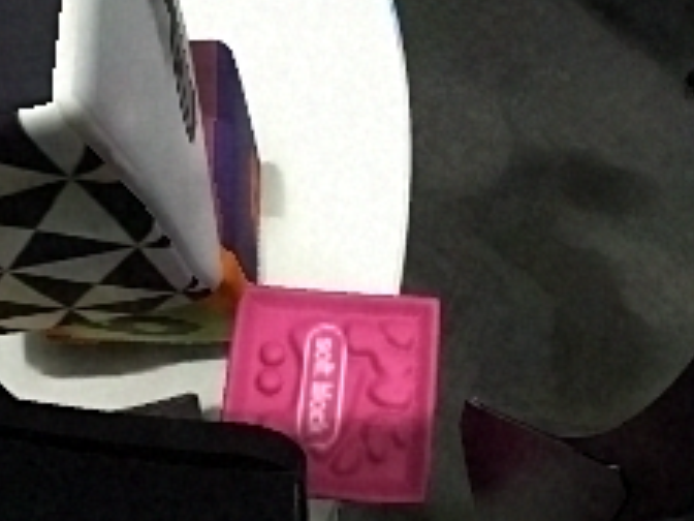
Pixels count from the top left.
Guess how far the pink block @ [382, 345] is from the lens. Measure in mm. 155 mm
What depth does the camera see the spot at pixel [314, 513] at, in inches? 7.4 in
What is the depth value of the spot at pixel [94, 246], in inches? 3.5 in
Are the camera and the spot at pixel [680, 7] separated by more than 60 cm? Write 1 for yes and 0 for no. 1
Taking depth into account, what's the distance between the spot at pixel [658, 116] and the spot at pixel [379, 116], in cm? 111.3 cm
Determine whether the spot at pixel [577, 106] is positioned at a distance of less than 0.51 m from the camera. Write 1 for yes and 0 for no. 0
